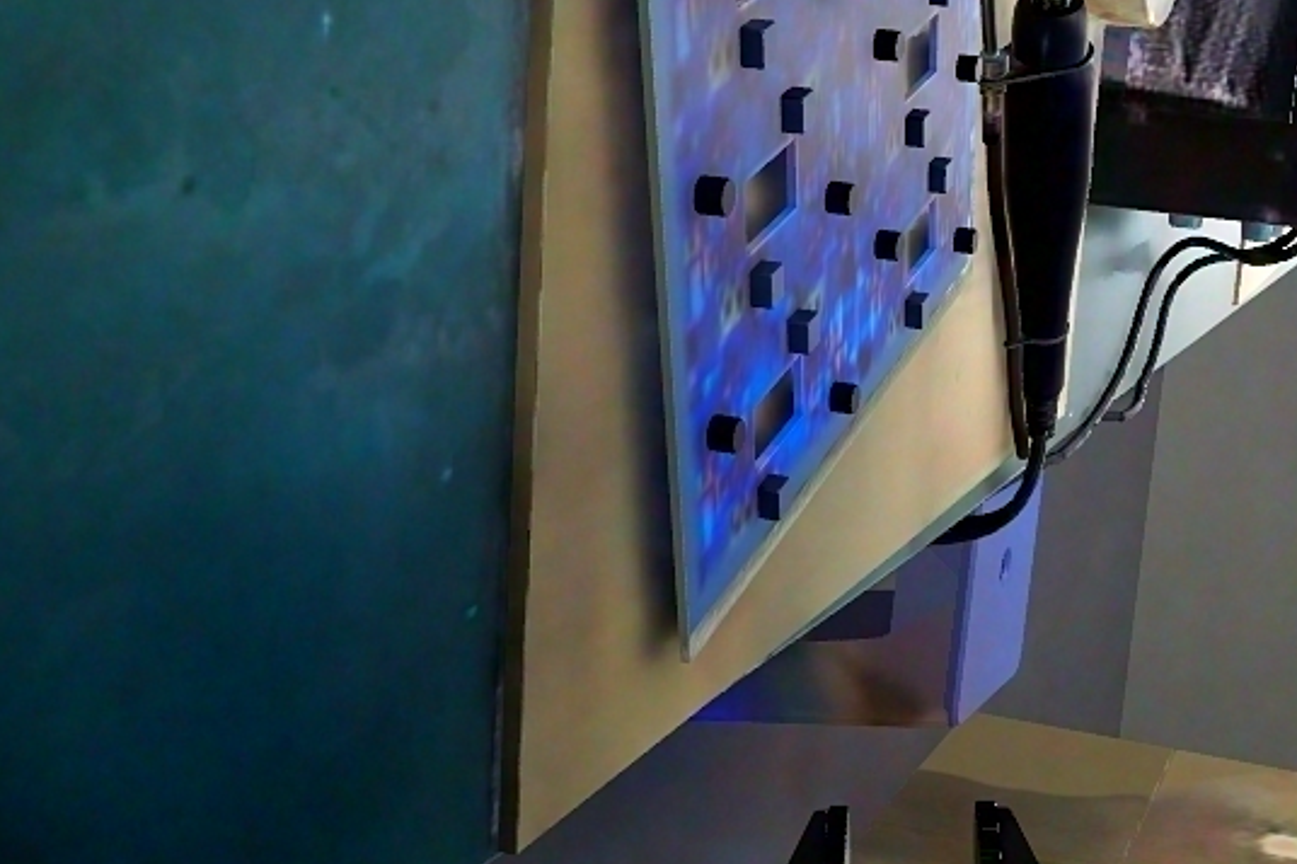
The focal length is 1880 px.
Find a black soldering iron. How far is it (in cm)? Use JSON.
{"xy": [1056, 100], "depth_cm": 44.7}
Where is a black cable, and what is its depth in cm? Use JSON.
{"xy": [1041, 441], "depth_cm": 52.2}
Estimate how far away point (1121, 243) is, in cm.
68.7
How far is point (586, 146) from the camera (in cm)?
25.1
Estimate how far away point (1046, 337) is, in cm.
49.9
